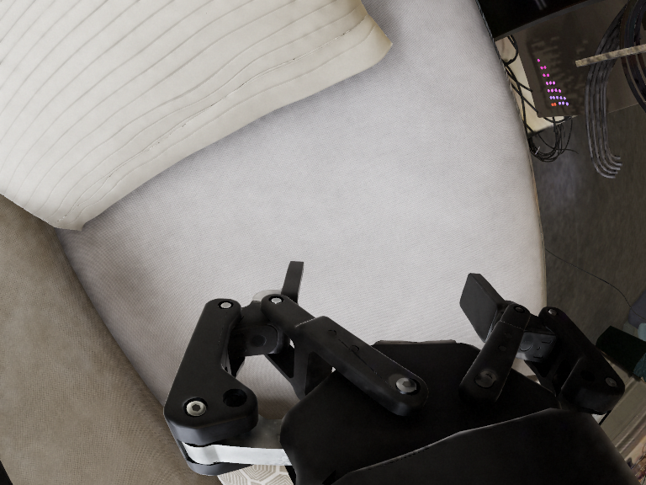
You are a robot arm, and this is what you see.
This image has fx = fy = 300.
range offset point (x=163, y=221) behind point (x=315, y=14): 5 inches
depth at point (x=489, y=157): 12 inches
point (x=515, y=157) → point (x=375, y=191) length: 8 inches
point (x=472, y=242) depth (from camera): 13 inches
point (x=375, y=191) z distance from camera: 11 inches
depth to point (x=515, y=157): 12 inches
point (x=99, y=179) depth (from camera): 8 inches
